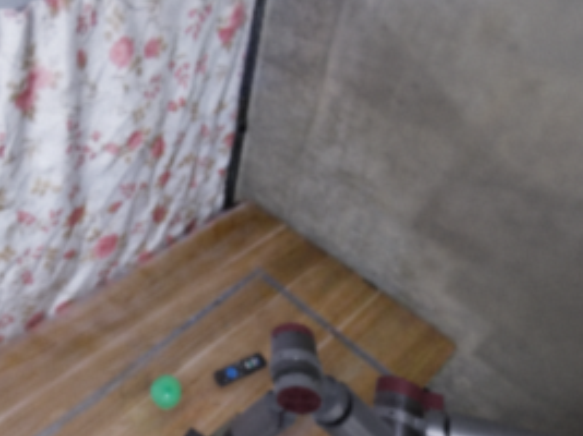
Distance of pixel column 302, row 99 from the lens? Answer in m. 1.32
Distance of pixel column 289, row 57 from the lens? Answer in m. 1.28
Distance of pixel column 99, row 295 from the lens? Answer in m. 1.20
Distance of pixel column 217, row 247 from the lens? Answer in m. 1.44
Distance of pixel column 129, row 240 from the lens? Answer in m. 1.25
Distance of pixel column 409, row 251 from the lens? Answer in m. 1.35
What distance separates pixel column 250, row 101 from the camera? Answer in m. 1.44
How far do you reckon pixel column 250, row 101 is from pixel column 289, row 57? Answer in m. 0.22
